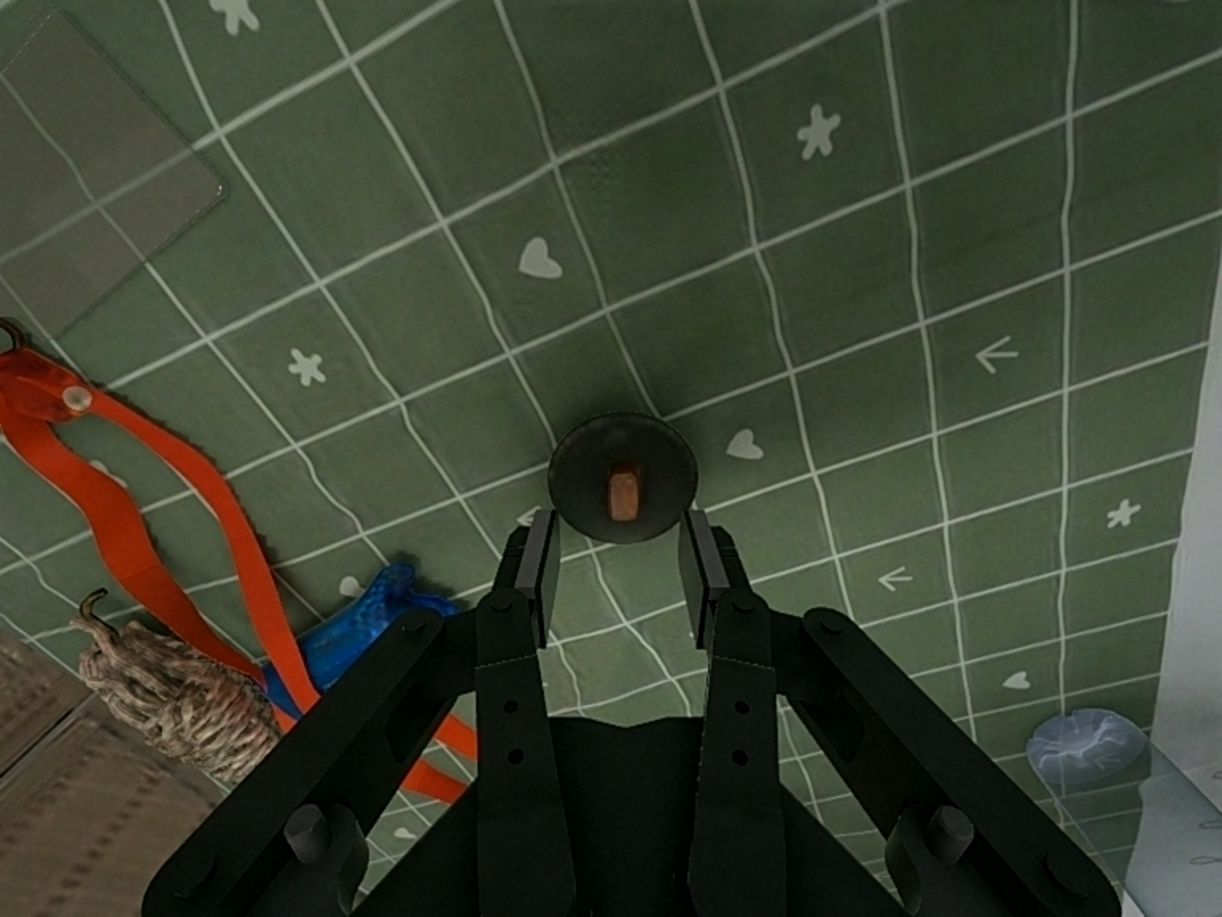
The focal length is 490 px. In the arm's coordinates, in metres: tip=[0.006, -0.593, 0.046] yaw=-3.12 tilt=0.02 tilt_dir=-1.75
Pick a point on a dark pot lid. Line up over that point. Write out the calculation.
Dark pot lid: at (595, 489)
Spot straight below the gripper: (617, 493)
Offset right in the image ≈ -0.009 m
Offset up in the image ≈ -0.003 m
Image right, in the arm's axes = (cos(yaw), sin(yaw)) = (cos(-3.12), sin(-3.12)) = (-1.000, -0.022)
Image up, in the arm's axes = (-sin(yaw), cos(yaw)) = (0.022, -1.000)
Move = offset right × image right + offset up × image up = -0.009 × (-1.000, -0.022) + (-0.003) × (0.022, -1.000) = (0.009, 0.003) m
Goal = tip + move = (0.006, -0.593) + (0.009, 0.003) = (0.015, -0.590) m
Length of the move = √(0.009² + 0.003²) = 0.009 m
Lined up before the move (within 0.02 m)? 0.009 < 0.02, so yes
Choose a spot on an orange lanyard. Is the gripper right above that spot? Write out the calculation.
Orange lanyard: at (62, 468)
Spot straight below the gripper: (617, 493)
Offset right in the image ≈ -0.224 m
Offset up in the image ≈ 0.001 m
Image right, in the arm's axes = (cos(yaw), sin(yaw)) = (cos(-3.12), sin(-3.12)) = (-1.000, -0.022)
Image up, in the arm's axes = (-sin(yaw), cos(yaw)) = (0.022, -1.000)
Move = offset right × image right + offset up × image up = -0.224 × (-1.000, -0.022) + 0.001 × (0.022, -1.000) = (0.224, 0.004) m
Goal = tip + move = (0.006, -0.593) + (0.224, 0.004) = (0.230, -0.589) m
Length of the move = √(0.224² + 0.004²) = 0.224 m
Lined up (within 0.02 m)? 0.224 ≥ 0.02, so no
